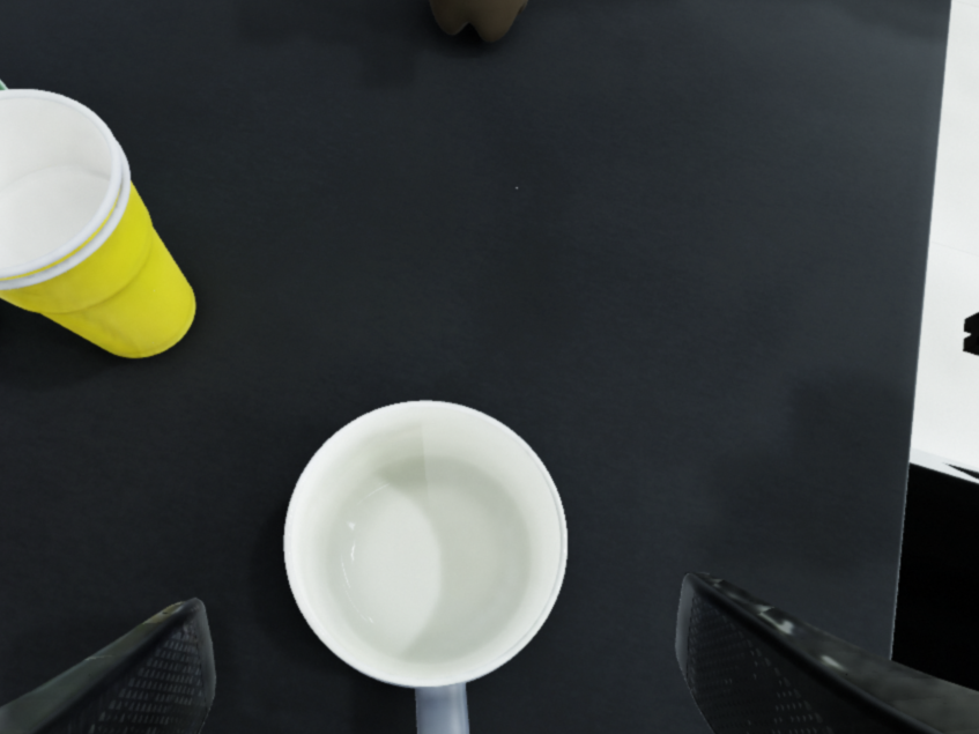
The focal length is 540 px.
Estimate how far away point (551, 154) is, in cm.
30.0
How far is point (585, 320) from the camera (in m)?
0.272
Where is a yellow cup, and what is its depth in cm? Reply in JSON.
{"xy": [136, 286], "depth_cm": 21.3}
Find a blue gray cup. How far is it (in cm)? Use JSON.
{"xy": [421, 511], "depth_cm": 23.6}
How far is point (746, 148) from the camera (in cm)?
30.8
